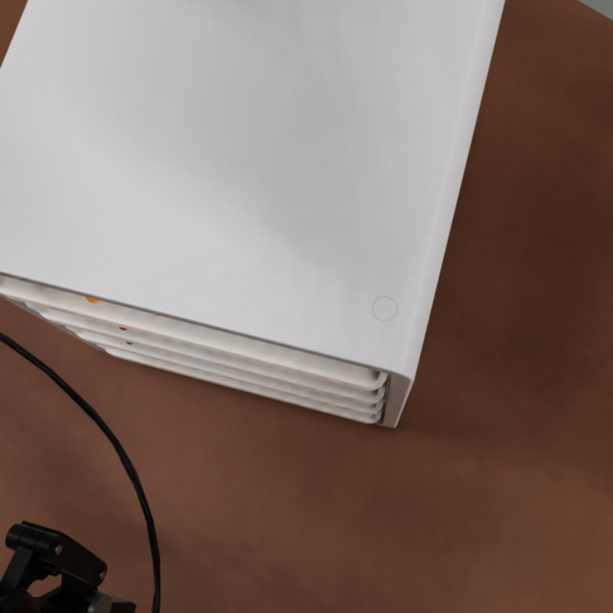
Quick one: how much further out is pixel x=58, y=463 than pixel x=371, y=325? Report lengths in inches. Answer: 11.4 inches
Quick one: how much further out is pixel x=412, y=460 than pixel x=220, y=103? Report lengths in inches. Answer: 8.9 inches
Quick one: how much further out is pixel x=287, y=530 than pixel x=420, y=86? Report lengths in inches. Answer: 9.0 inches
